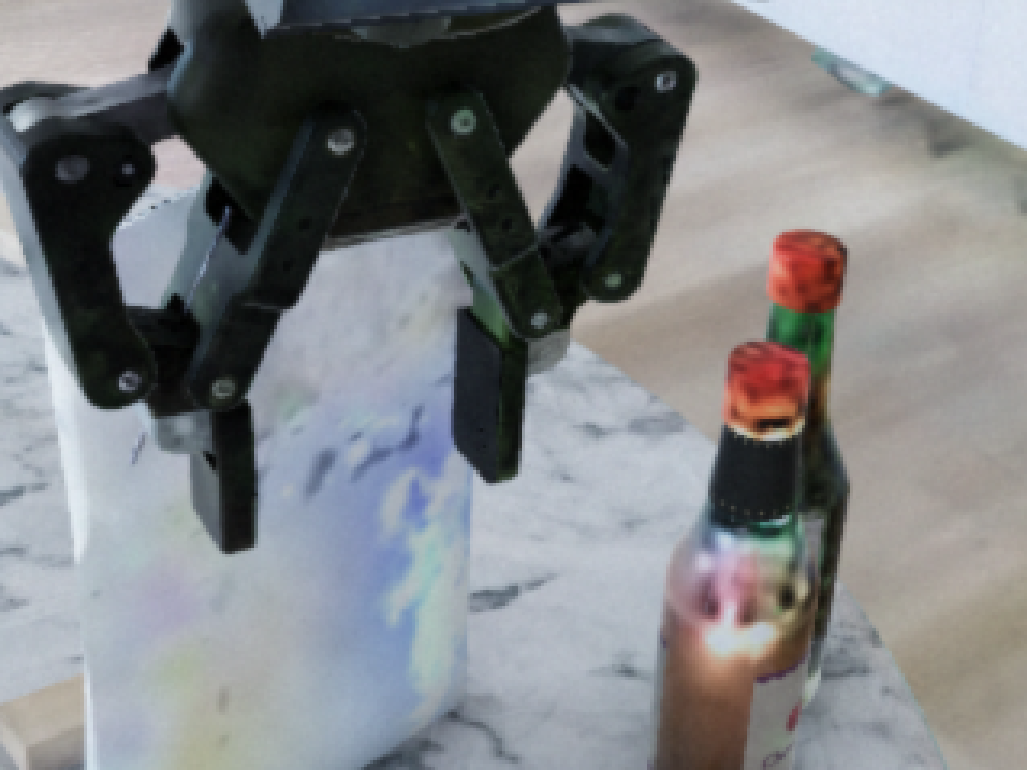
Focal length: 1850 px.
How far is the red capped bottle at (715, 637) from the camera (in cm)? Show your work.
True size: about 4.9 cm
Endpoints: (657, 630), (810, 649)
Size in the image = sqrt((810 - 657)^2 + (649 - 630)^2) = 154 px
Depth = focal length * true size / size in the image = 1850 * 4.9 / 154 = 58.9 cm
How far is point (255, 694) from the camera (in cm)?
56.8
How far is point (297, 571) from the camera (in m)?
0.561
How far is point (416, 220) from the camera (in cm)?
37.4
